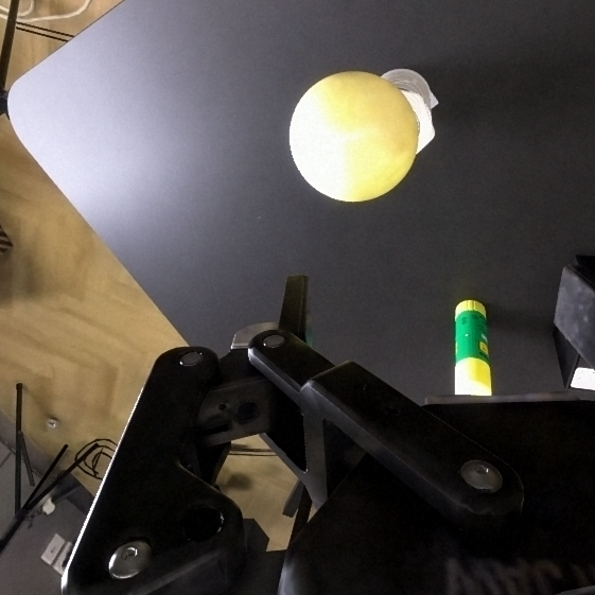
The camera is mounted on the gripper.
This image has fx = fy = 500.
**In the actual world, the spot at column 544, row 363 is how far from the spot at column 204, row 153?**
around 422 millimeters

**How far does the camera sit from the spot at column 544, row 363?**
around 544 millimeters

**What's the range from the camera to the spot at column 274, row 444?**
around 121 millimeters

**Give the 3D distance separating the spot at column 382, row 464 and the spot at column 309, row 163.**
around 211 millimeters

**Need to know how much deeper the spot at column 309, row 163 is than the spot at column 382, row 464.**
around 186 millimeters

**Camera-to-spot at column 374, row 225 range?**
around 490 millimeters

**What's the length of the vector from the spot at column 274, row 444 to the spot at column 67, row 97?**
around 485 millimeters

